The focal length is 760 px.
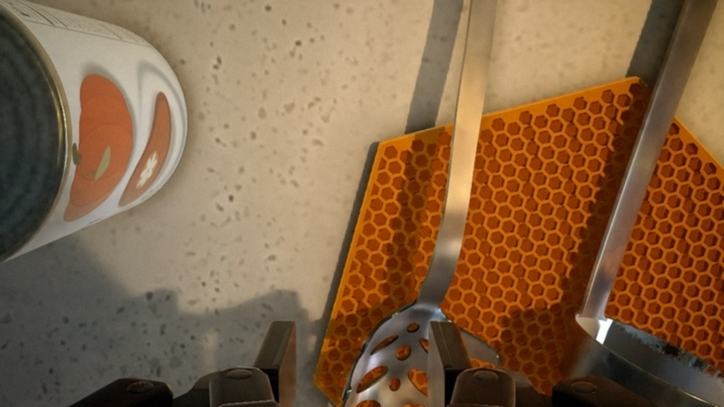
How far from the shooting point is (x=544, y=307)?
0.29 meters

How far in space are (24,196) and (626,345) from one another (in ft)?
0.71

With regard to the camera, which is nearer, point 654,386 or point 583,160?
point 654,386

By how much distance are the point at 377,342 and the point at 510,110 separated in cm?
9.8

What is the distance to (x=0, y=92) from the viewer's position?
18.4 centimetres

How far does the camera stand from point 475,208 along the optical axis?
286mm

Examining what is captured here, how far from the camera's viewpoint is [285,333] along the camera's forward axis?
185mm

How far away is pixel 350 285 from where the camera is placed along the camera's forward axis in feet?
0.95

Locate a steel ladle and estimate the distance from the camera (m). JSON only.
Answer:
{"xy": [633, 347], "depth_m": 0.288}

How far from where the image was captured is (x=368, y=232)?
0.29m

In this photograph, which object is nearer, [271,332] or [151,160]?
[271,332]

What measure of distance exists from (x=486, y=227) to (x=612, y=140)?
57 mm

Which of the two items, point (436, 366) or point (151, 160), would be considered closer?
point (436, 366)

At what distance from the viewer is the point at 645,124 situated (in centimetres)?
26.7

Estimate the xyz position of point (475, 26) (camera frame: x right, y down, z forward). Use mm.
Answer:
(38, -60, 257)

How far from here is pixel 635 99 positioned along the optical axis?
0.28m

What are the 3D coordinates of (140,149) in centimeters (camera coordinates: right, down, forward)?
(-6.9, -1.7, 23.6)

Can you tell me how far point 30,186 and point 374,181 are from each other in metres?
0.13
